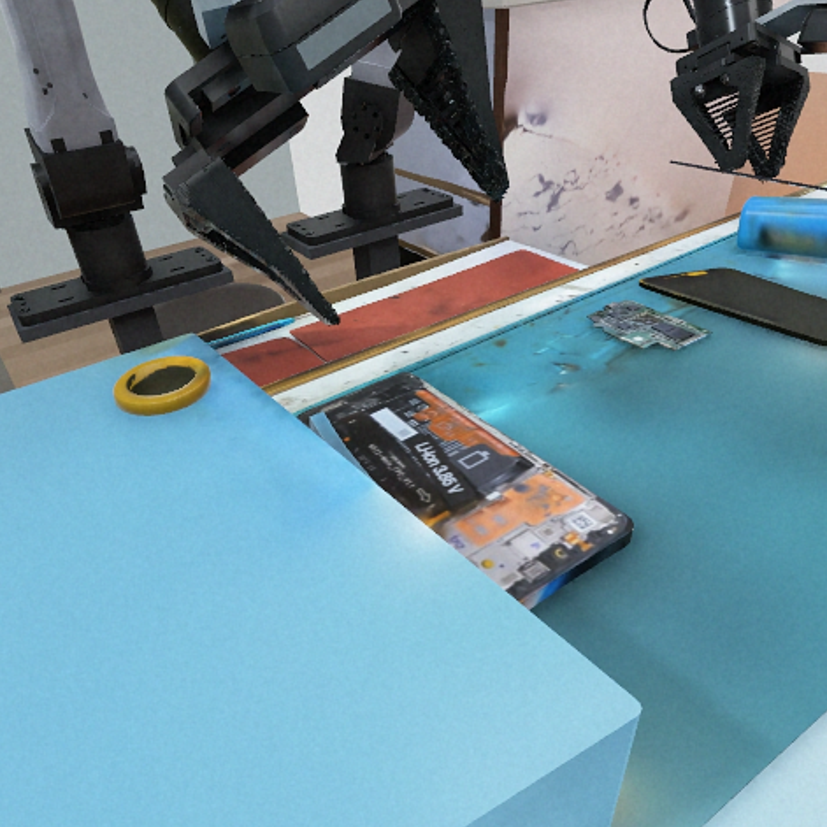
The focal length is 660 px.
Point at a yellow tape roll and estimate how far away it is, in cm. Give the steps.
Location: (176, 376)
Opposite edges: (114, 395), (210, 376)
Size in pixels = √((210 − 114)² + (395 − 376)²) = 98 px
Physical size ≈ 3.3 cm
Distance = focal length × physical size / size in pixels = 660 × 3.3 / 98 = 22.2 cm
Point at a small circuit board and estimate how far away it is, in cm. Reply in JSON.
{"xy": [671, 332], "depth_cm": 40.2}
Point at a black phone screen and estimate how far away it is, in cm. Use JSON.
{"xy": [708, 294], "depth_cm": 43.9}
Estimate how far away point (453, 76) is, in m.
0.265
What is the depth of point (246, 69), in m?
0.206
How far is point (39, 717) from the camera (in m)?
0.133
